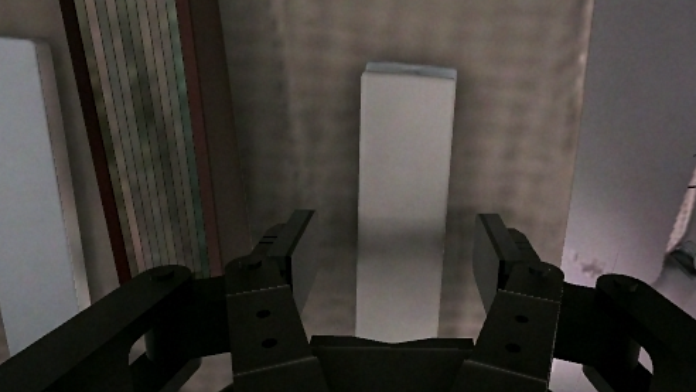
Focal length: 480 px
As for the spot at pixel (4,212) and the spot at pixel (193,44), the farther away is the spot at pixel (4,212).
From the camera's viewpoint, the closer of the spot at pixel (87,31) and the spot at pixel (30,330) is the spot at pixel (87,31).
The nearer to the camera, of the spot at pixel (302,371) and the spot at pixel (193,82), is the spot at pixel (302,371).
The distance between the lens and the spot at pixel (296,272) is 13.1 cm.
